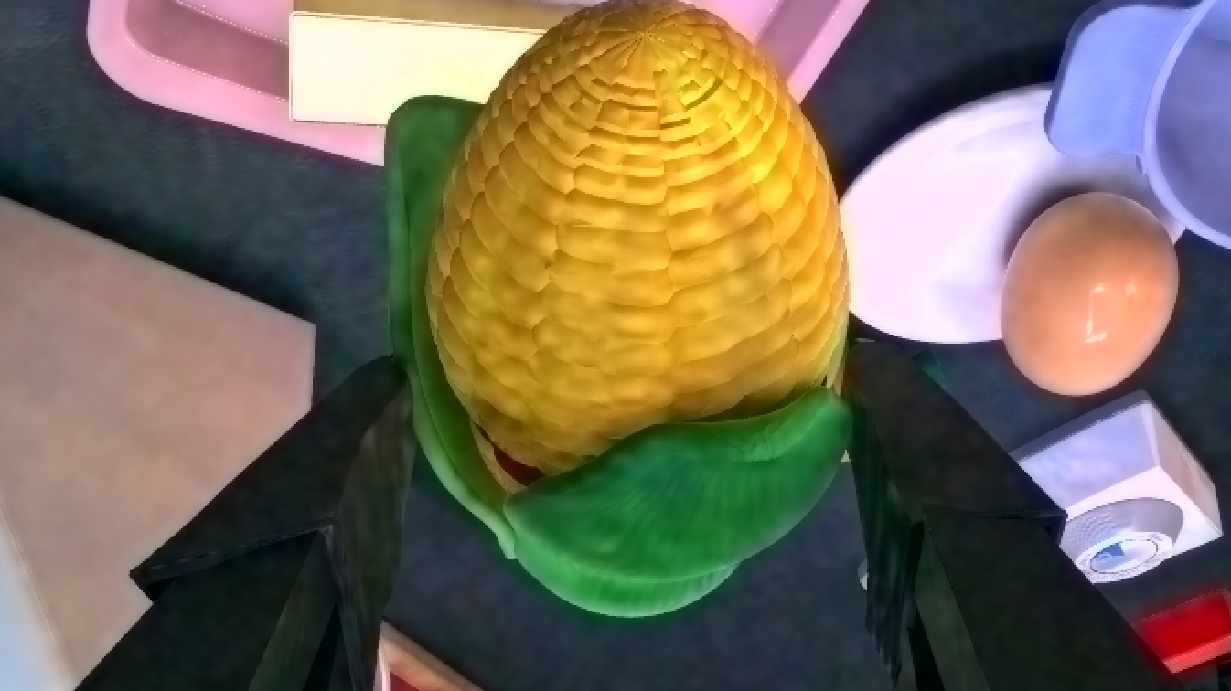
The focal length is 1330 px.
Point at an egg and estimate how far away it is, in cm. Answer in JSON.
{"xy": [1092, 324], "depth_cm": 33.0}
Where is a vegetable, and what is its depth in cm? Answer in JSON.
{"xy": [620, 302], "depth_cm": 10.3}
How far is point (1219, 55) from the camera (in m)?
0.318
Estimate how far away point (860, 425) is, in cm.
12.7
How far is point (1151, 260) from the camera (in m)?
0.327
